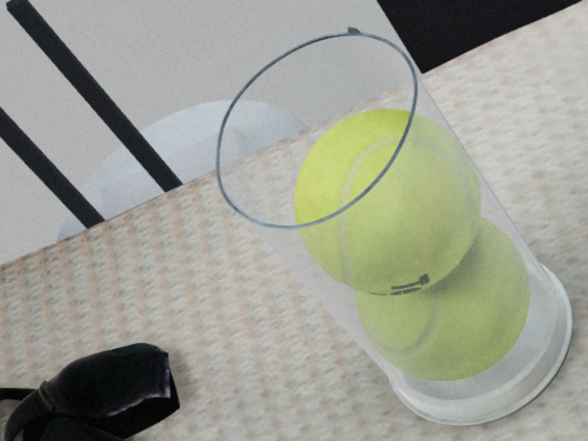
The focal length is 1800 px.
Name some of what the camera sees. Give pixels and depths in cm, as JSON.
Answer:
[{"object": "black strap", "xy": [70, 402], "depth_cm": 74.0}, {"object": "clear plastic cylinder", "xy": [468, 301], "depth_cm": 62.3}]

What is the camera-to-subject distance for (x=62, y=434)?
74.0 centimetres

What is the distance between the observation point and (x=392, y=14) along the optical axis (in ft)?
3.024

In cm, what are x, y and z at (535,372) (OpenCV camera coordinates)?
(9.0, 5.7, 67.0)

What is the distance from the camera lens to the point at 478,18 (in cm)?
93.5

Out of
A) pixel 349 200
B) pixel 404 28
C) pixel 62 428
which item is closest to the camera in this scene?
pixel 349 200

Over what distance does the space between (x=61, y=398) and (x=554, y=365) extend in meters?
0.208

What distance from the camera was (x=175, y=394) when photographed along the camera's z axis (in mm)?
748

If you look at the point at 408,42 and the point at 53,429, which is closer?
the point at 53,429

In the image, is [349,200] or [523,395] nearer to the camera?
[349,200]

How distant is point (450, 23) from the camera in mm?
934

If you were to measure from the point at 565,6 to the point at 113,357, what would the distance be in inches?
13.05

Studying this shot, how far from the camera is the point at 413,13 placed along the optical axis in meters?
0.924

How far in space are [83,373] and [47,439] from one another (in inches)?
1.23

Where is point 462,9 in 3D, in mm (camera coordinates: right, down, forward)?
(87, -109, 928)

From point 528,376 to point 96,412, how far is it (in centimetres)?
18.0

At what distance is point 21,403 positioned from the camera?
76.1 centimetres

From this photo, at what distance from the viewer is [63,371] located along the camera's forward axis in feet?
2.486
